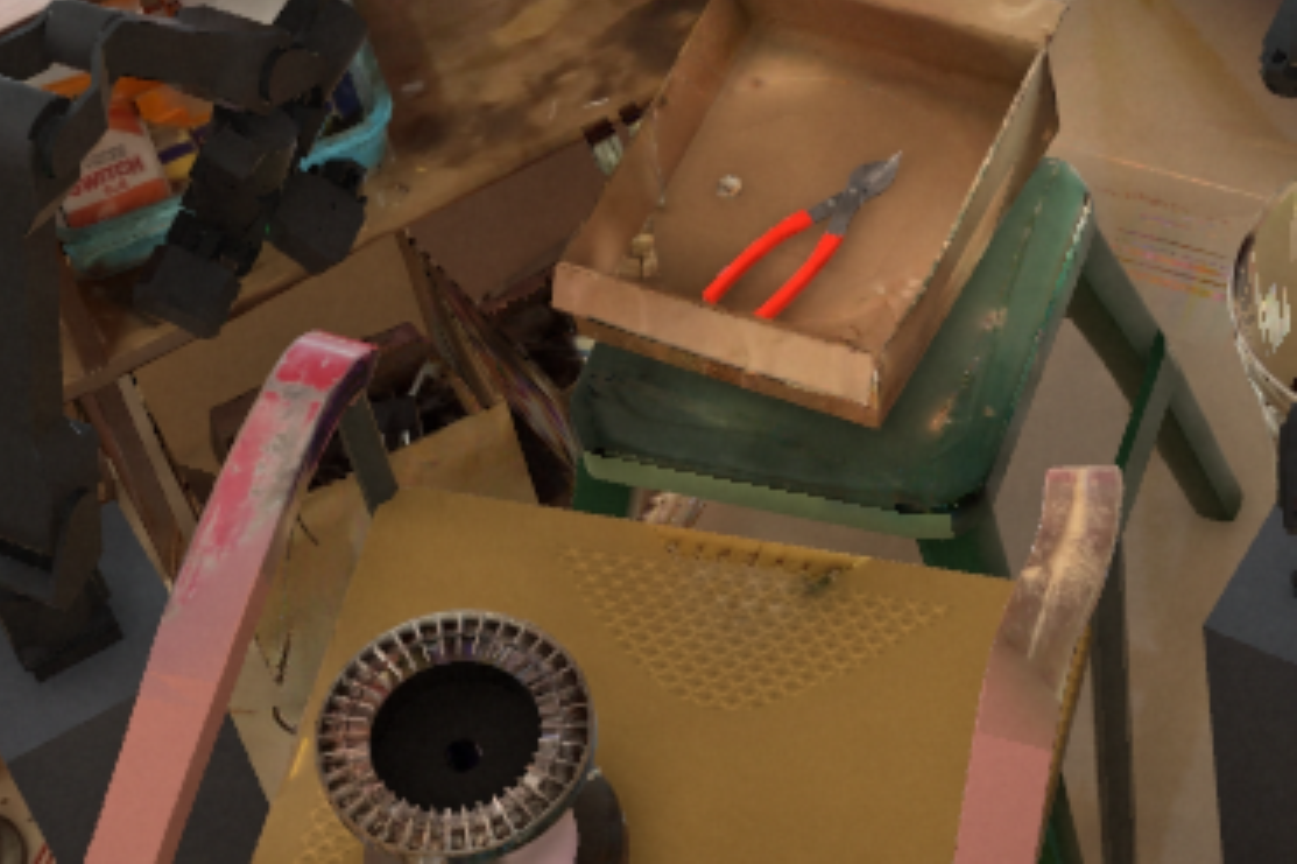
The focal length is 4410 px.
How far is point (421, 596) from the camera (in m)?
2.716
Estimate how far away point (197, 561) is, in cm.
253.9
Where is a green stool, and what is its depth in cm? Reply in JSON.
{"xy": [700, 418], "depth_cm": 276.4}
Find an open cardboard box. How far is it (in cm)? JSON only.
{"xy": [956, 64], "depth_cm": 284.3}
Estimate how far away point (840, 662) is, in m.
2.631
